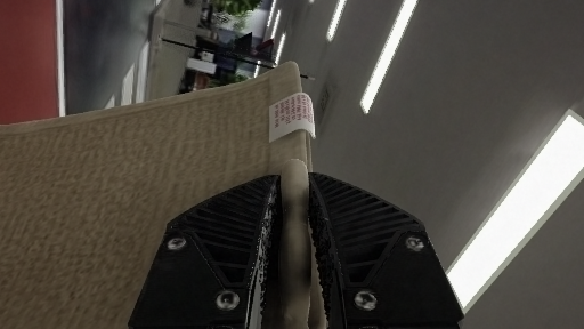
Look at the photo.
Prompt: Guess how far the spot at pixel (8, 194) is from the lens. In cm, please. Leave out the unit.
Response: 21.8

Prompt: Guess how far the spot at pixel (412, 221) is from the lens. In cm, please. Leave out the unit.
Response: 11.6

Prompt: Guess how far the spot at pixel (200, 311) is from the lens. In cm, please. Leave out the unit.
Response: 8.6

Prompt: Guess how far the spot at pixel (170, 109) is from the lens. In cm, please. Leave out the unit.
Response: 23.5

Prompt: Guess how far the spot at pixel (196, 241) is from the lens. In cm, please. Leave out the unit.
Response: 10.6

